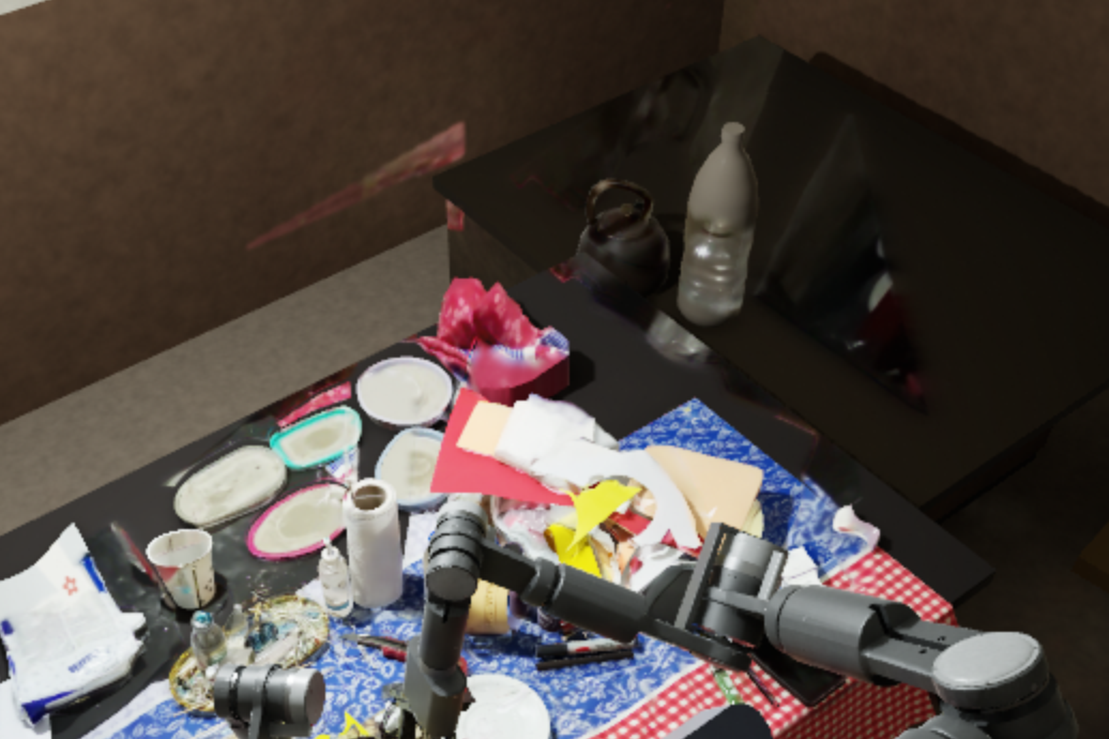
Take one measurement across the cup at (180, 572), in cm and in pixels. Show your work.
Physical size ≈ 11.4 cm
Opposite edges: (178, 531), (183, 607)
Apparent size = √((183 − 178)² + (607 − 531)²) = 76 px
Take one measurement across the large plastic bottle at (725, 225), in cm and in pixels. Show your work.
Physical size ≈ 12.2 cm
Opposite edges: (685, 220), (754, 229)
Apparent size = √((754 − 685)² + (229 − 220)²) = 70 px
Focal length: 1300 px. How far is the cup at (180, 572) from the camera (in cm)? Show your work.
Depth = focal length × physical size ÷ apparent size = 1300 × 11.4 ÷ 76 = 195.0 cm
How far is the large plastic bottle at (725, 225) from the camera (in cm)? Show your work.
Depth = focal length × physical size ÷ apparent size = 1300 × 12.2 ÷ 70 = 226.6 cm
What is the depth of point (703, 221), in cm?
230.1
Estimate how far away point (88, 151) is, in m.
2.935
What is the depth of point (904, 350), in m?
2.417
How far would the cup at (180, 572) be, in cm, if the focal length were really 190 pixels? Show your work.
Depth = focal length × physical size ÷ apparent size = 190 × 11.4 ÷ 76 = 28.5 cm
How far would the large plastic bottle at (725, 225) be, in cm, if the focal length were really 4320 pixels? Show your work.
Depth = focal length × physical size ÷ apparent size = 4320 × 12.2 ÷ 70 = 752.9 cm
